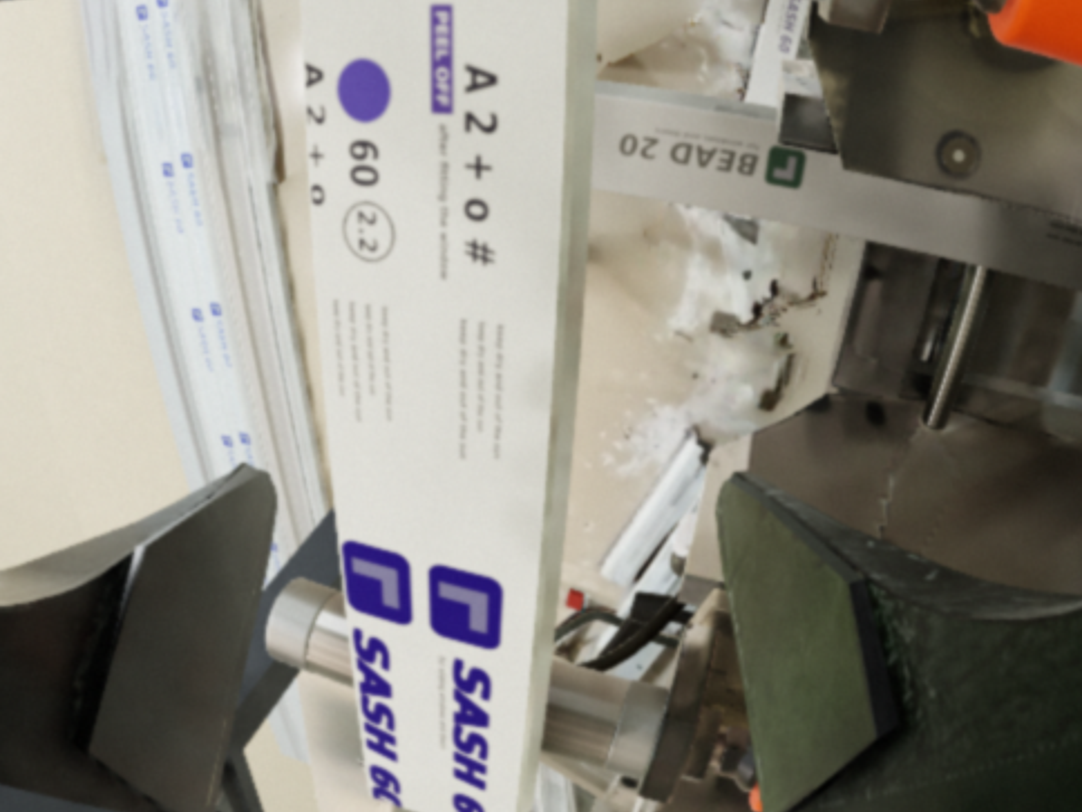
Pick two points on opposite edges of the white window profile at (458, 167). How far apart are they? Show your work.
True span ~ 5.8 cm
Endpoints: (308, 167), (591, 167)
Span in pixels = 591 - 308 = 283 px
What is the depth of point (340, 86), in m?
0.154
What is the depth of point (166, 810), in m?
0.100
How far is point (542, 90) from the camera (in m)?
0.139
